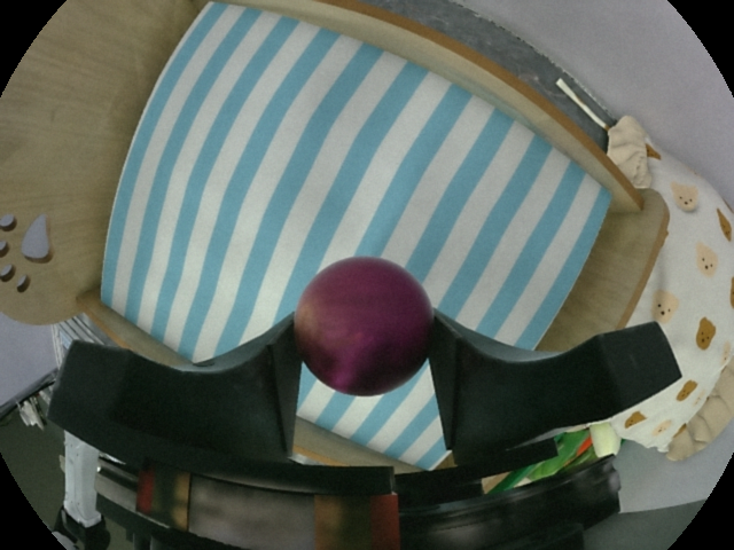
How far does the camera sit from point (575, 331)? Roughly 20.2 cm from the viewpoint.
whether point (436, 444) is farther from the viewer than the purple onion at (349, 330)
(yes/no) Yes.
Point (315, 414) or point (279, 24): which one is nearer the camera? Point (279, 24), I think.
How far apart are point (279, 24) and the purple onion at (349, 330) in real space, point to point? 24.8 cm or so.
